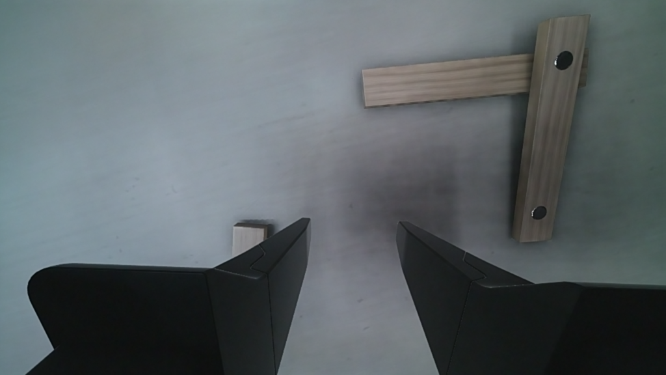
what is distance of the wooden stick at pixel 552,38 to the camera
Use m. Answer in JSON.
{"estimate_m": 0.106}

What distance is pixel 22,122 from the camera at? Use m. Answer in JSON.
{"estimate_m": 0.131}

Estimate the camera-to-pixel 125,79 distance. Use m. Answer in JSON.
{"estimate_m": 0.126}

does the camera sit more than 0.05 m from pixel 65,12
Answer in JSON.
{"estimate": true}

